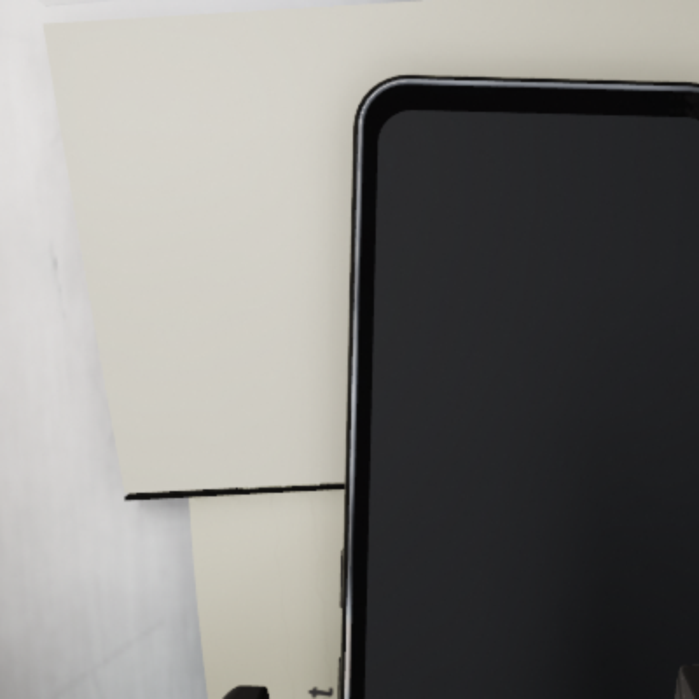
How far must you still advance to be level with the black smartphone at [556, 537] (inches)? Round it. Tell me briefly.
Still 5 inches.

How far sideways, vertically and forward or back is the surface at [327, 55] from the tool tip (inches)? Round it. Tell me briefly.
Approximately 1 inch left, 0 inches up and 7 inches forward.

what's the forward distance to the surface at [622, 668] from the fingertips along the approach axis
Report lengths in inches. Round it. Tell me briefly.
5 inches along the approach axis.

